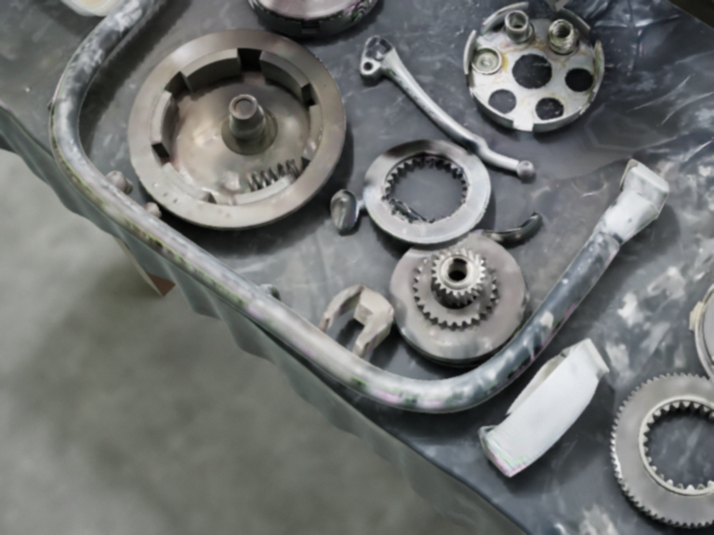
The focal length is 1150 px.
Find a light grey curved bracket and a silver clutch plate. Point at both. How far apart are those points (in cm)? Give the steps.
Light grey curved bracket: pixel (513, 449), depth ≈ 77.8 cm
Silver clutch plate: pixel (522, 114), depth ≈ 89.2 cm
Offset across the image ≈ 24.2 cm
Depth offset = 89.2 − 77.8 = 11.4 cm
Total distance = √(offset across the image² + depth offset²) = √(24.2² + 11.4²) = 26.8 cm
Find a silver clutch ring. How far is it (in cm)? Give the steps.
Pixel: (387, 212)
Edges: (362, 192), (490, 192)
Size in the image = 490 − 362 = 128 px
True size ≈ 9.5 cm
Depth = focal length × true size ÷ size in the image = 1150 × 9.5 ÷ 128 = 85.4 cm
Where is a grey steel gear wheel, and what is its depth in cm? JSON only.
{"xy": [629, 474], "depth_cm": 78.3}
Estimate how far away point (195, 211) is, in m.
0.85
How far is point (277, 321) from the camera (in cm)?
80.4
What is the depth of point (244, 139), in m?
0.89
